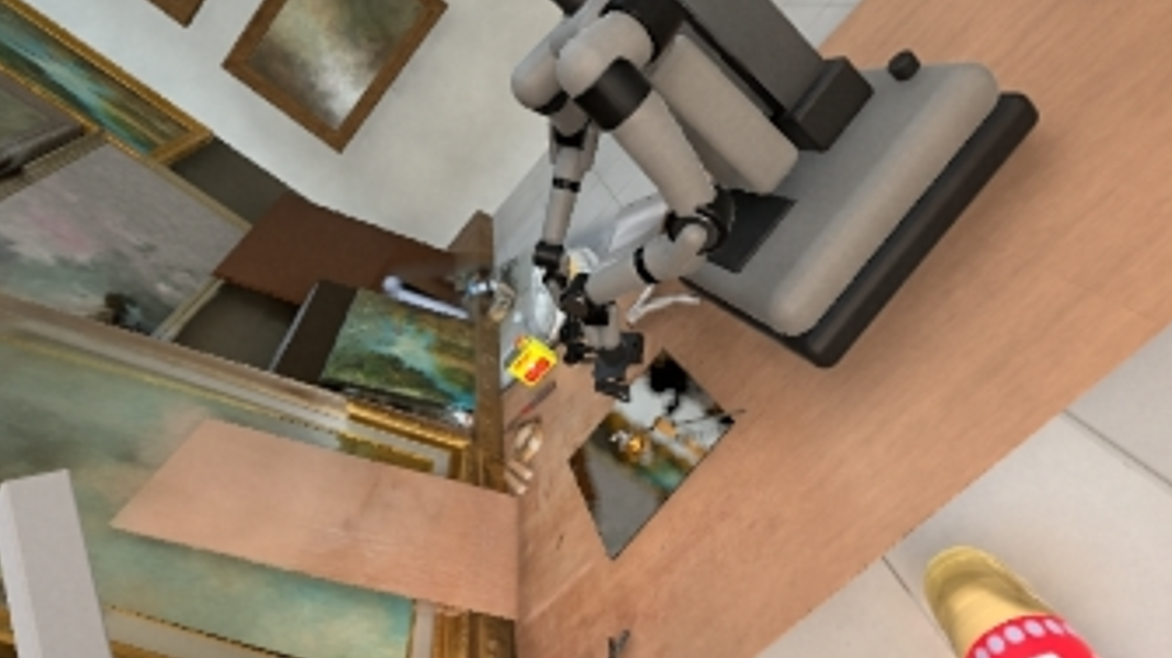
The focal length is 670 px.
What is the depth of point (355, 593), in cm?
129.3
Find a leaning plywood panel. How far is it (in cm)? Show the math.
Pixel: (264, 481)
Edge pixels: (156, 472), (517, 557)
Size in the image = sqrt((517 - 156)**2 + (557 - 472)**2) = 371 px
Physical size ~ 75.7 cm
Distance from the camera = focal length * physical size / size in the image = 670 * 75.7 / 371 = 136.7 cm
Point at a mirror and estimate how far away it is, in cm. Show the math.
Pixel: (620, 491)
Edge pixels: (589, 510), (698, 385)
Size in the image = sqrt((698 - 589)**2 + (510 - 385)**2) = 166 px
Physical size ~ 34.0 cm
Distance from the camera = focal length * physical size / size in the image = 670 * 34.0 / 166 = 137.2 cm
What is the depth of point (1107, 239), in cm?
84.0
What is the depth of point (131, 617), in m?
1.071
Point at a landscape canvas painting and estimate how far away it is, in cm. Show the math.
Pixel: (446, 355)
Edge pixels: (339, 334), (474, 373)
Size in the image = sqrt((474 - 339)**2 + (373 - 334)**2) = 141 px
Physical size ~ 43.8 cm
Distance from the camera = focal length * physical size / size in the image = 670 * 43.8 / 141 = 208.1 cm
